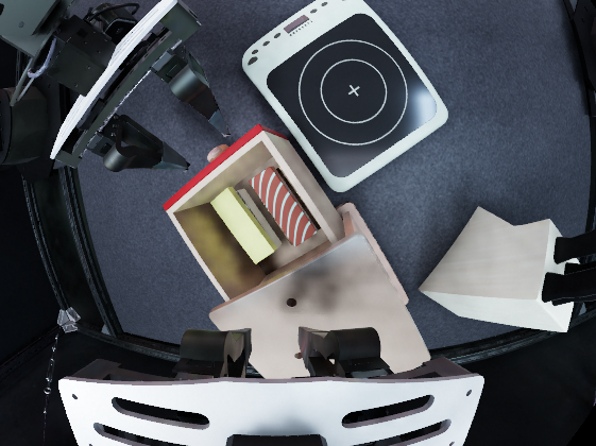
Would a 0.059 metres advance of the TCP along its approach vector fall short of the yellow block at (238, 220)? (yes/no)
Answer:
Yes
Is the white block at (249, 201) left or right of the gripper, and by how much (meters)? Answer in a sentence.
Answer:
The arm's lateral step to align the jaws with the white block at (249, 201) is 0.024 metres to the left.
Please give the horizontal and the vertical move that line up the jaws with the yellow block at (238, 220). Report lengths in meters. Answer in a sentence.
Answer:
Relative to where the gripper currently aims, the yellow block at (238, 220) lies 0.034 metres to the left and 0.088 metres up.
